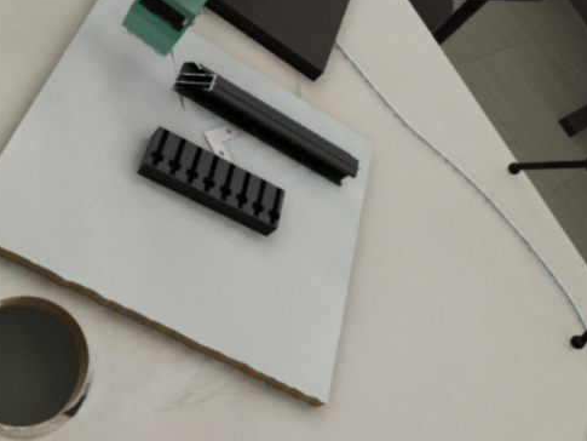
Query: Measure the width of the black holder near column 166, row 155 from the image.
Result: ~4.1 cm.
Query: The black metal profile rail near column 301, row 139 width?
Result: ~3.1 cm.
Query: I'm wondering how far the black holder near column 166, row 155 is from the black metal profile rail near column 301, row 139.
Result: ~12.7 cm.
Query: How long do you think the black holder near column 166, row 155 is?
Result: ~11.9 cm.
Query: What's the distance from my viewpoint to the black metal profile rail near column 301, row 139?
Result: ~59.5 cm.
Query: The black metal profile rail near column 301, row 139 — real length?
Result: ~17.8 cm.
